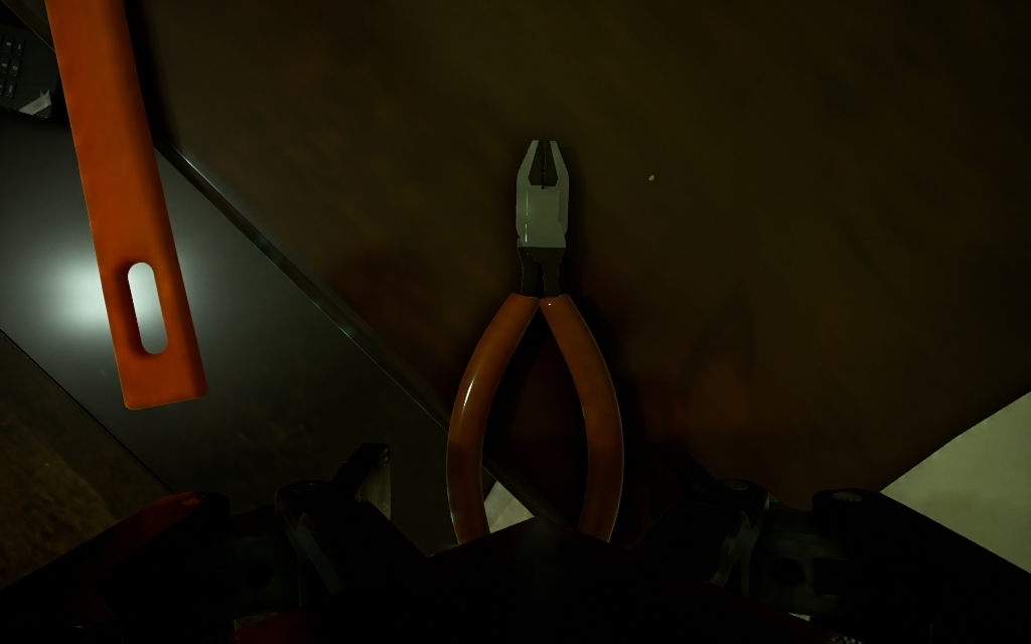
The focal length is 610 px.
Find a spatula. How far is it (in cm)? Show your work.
Location: (88, 73)
Opposite edges: (86, 206), (162, 191)
Size in the image = sqrt((162 - 86)^2 + (206 - 191)^2) = 77 px
Physical size ≈ 2.0 cm
Depth = focal length * physical size / size in the image = 610 * 2.0 / 77 = 15.8 cm
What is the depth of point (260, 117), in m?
0.174
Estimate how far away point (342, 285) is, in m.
0.176
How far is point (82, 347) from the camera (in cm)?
43.2
